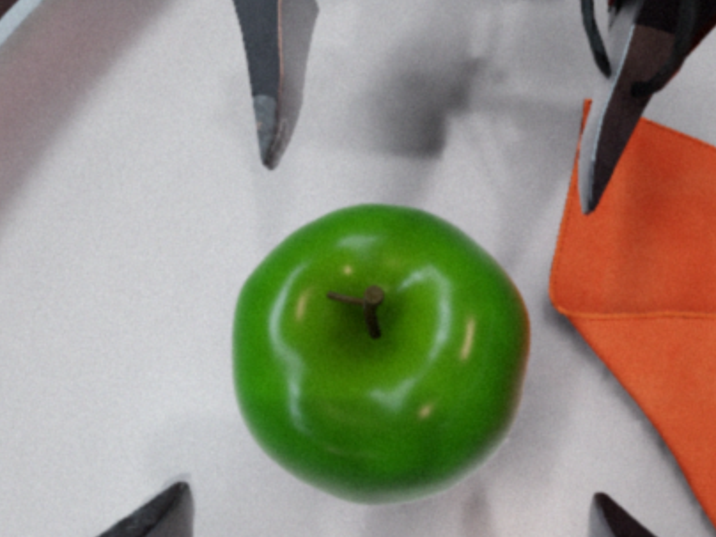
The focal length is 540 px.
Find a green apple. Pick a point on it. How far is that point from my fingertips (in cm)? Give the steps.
Where the fingertips would meet: pixel (391, 513), depth ≈ 10.8 cm
Green apple: pixel (362, 319), depth ≈ 12.9 cm
Ahead = object depth - fingertip depth = 12.9 - 10.8 = 2.1 cm
Right of the fingertips ≈ -0.8 cm
Down from the fingertips ≈ -4.1 cm
Distance = √(ahead² + right² + down²) = √(2.1² + (-0.8)² + (-4.1)²) = 4.7 cm
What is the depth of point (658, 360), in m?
0.18
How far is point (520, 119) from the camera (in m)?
0.23
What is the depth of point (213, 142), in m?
0.22
